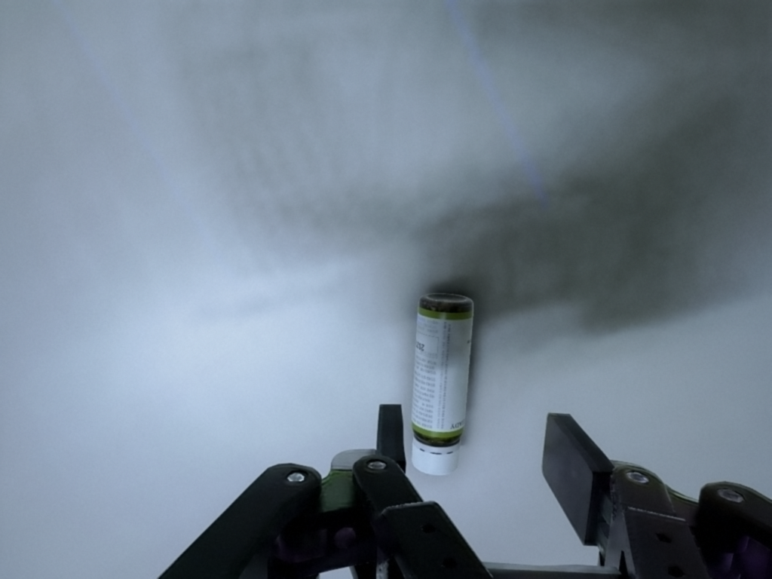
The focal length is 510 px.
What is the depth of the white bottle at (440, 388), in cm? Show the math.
Physical size ≈ 7.0 cm
Edge pixels: (437, 454), (446, 294)
Apparent size = √((446 - 437)² + (454 - 294)²) = 160 px
Distance = focal length · physical size / apparent size = 510 · 7.0 / 160 = 22.3 cm
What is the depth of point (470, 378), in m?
0.240
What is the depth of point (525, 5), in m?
0.211
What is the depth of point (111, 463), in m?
0.245
